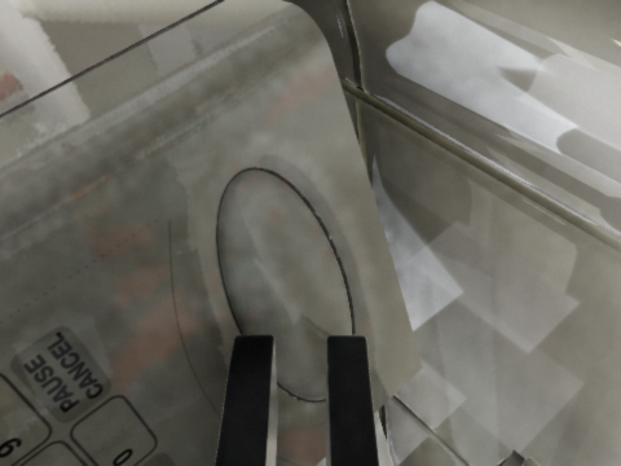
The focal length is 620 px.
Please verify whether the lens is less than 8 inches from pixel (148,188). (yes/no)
Yes
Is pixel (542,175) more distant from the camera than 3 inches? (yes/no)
Yes
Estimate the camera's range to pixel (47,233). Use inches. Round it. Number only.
4
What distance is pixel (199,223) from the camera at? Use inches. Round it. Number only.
4
